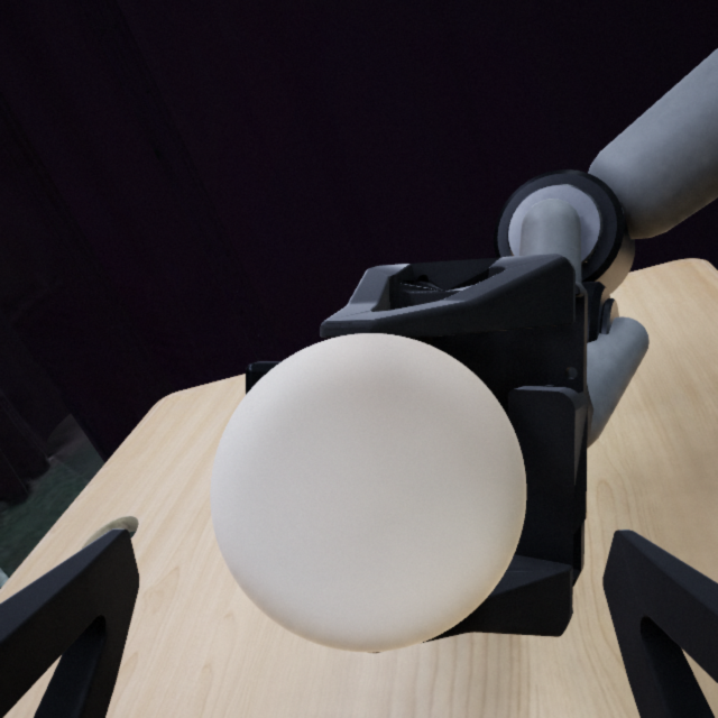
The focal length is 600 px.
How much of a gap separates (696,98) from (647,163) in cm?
3.3

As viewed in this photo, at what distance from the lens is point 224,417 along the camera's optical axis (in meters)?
0.608

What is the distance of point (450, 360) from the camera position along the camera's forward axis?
119mm

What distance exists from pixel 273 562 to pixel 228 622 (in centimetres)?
27.5

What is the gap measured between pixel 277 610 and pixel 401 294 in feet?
0.338

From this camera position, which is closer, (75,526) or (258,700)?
(258,700)

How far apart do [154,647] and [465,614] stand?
0.308 meters

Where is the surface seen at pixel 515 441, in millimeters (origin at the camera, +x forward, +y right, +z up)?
(119, 31, -16)

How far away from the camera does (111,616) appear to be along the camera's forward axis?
0.102m

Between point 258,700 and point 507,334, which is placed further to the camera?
point 258,700

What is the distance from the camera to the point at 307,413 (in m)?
0.114

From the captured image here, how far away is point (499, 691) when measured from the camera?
0.261 metres

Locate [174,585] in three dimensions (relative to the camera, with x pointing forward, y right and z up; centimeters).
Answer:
(40.5, -12.5, -15.3)

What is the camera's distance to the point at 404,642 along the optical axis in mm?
118

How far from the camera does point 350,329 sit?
12.8 cm

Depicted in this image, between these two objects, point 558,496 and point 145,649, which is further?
point 145,649

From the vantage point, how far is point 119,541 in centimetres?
10.5
